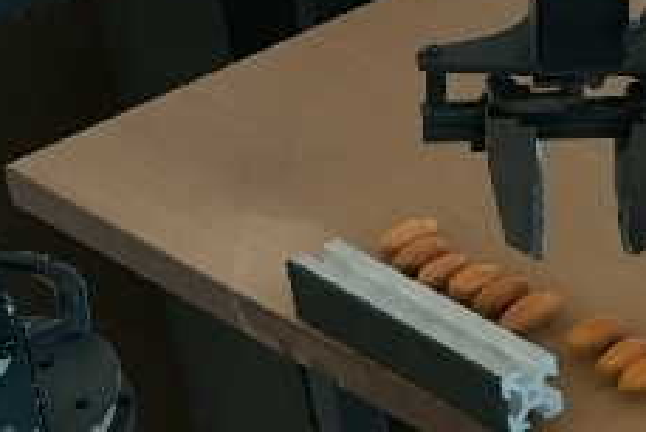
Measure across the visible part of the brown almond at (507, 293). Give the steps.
Real size ~ 2.0 cm
Edges: (476, 309), (529, 282)
Size in pixels = sqrt((529 - 476)**2 + (309 - 282)**2) = 59 px
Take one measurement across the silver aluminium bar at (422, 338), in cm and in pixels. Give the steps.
Real size ~ 2.9 cm
Edges: (401, 378), (445, 296)
Size in pixels = sqrt((445 - 401)**2 + (378 - 296)**2) = 93 px
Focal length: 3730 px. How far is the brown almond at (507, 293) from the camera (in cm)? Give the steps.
Depth = focal length * real size / size in pixels = 3730 * 2.0 / 59 = 126.4 cm
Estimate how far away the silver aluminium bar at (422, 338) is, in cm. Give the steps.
Depth = focal length * real size / size in pixels = 3730 * 2.9 / 93 = 116.3 cm
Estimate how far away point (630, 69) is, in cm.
113.5
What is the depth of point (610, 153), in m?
1.30
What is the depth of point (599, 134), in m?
1.15
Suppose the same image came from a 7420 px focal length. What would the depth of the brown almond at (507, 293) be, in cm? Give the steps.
Depth = focal length * real size / size in pixels = 7420 * 2.0 / 59 = 251.5 cm
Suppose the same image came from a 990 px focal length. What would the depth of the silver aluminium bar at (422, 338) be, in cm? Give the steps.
Depth = focal length * real size / size in pixels = 990 * 2.9 / 93 = 30.9 cm
